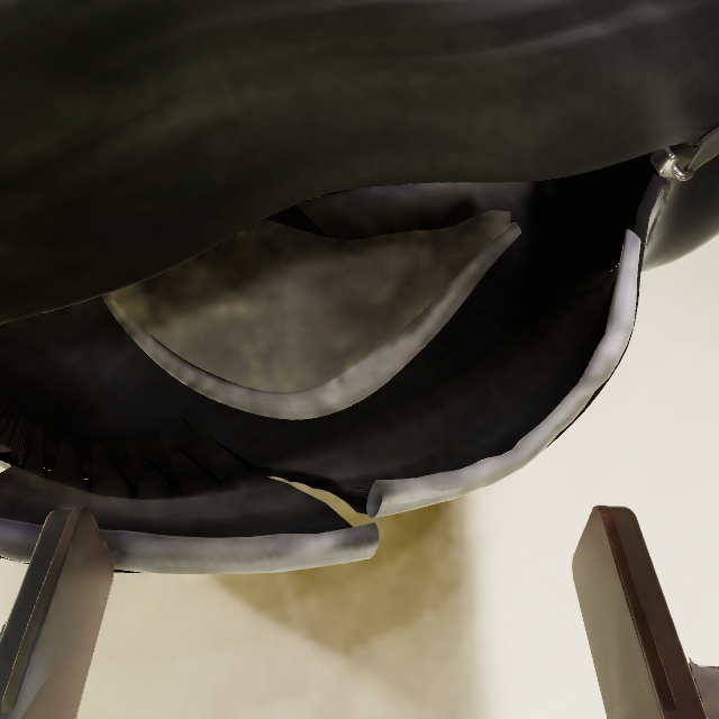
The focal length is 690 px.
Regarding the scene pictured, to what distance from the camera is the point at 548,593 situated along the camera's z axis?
30.3 cm

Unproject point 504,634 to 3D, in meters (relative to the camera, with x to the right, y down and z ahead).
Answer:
(0.061, 0.115, 0.290)

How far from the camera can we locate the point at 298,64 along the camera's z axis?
14.1 centimetres

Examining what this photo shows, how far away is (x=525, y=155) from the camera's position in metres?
0.153

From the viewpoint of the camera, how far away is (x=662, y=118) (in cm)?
17.7

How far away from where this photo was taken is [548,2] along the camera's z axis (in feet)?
0.555

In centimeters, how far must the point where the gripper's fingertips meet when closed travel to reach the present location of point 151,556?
4.3

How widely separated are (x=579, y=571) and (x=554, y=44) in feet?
0.380

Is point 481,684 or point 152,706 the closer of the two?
point 152,706

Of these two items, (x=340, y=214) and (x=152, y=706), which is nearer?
(x=152, y=706)

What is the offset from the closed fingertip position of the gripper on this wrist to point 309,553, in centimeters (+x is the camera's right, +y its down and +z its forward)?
(-0.8, 2.0, 1.8)

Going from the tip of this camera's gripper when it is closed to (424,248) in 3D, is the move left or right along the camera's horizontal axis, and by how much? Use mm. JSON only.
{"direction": "right", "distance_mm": 27}

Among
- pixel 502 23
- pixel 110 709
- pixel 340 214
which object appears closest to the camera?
pixel 502 23

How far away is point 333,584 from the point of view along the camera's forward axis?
0.917 feet

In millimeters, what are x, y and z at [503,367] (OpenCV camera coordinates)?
(53, 3, 252)

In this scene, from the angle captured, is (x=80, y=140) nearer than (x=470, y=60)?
Yes

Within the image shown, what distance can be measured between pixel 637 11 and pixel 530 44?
0.147 ft

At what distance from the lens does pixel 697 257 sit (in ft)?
1.382

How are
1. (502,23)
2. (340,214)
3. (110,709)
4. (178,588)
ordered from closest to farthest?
(502,23) → (110,709) → (178,588) → (340,214)

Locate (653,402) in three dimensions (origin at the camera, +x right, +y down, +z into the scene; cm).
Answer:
(15.5, 2.3, 36.4)

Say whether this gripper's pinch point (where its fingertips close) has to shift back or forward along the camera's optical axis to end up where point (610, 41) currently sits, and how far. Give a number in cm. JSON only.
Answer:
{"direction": "forward", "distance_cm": 3.1}

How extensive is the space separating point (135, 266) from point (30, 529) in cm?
5.6

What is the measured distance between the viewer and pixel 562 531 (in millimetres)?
317

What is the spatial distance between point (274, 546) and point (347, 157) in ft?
0.276

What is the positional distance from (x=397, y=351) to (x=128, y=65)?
0.408ft

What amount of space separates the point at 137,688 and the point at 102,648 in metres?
0.019

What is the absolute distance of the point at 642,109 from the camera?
170 millimetres
